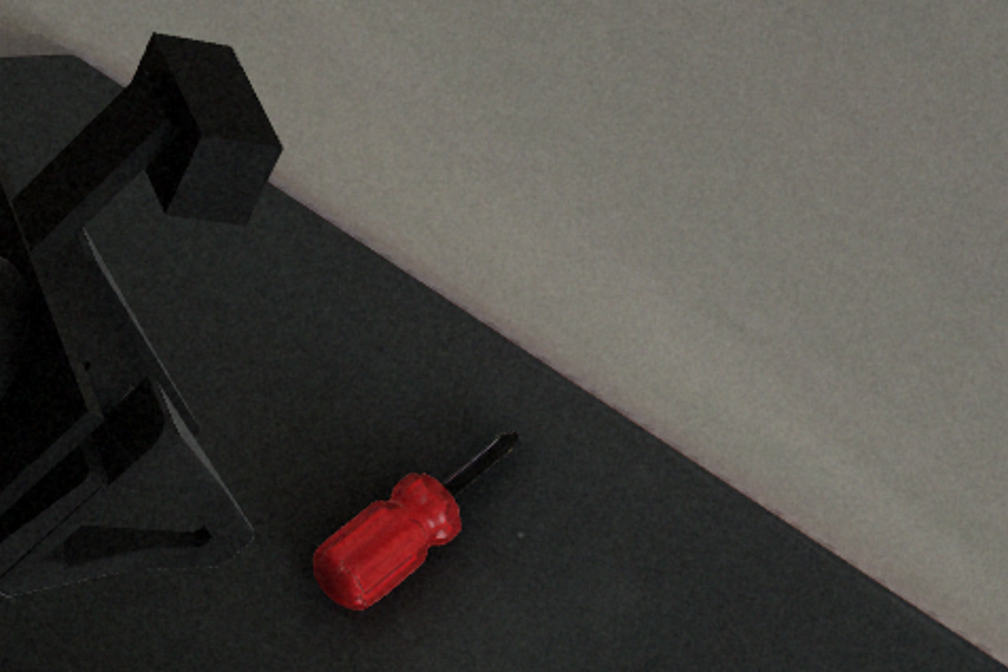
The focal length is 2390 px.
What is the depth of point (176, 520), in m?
0.764
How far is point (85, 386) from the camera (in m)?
0.577
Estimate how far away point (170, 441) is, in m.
0.595
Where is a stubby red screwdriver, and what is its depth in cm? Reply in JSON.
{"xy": [422, 518], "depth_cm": 74.9}
